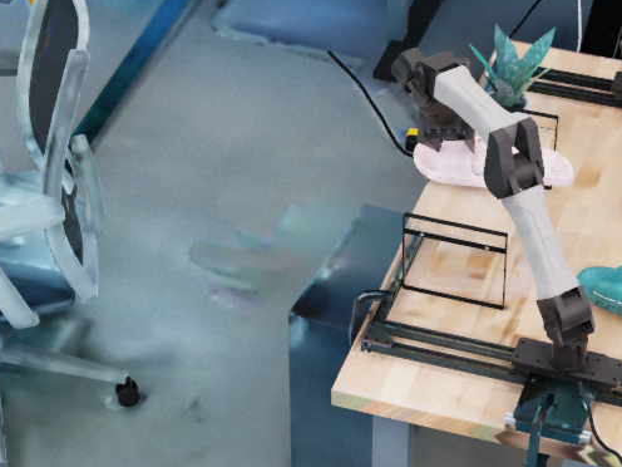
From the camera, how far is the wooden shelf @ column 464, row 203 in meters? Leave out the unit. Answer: 3.88
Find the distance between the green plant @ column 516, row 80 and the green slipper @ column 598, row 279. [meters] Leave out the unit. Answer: 0.51
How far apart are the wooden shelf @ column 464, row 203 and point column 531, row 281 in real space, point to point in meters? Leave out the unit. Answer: 0.21
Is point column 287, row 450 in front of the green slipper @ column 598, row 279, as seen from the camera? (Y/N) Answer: N
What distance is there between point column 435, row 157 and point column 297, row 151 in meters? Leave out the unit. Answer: 1.78
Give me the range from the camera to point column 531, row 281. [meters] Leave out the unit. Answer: 3.92
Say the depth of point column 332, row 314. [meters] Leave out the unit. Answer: 4.42
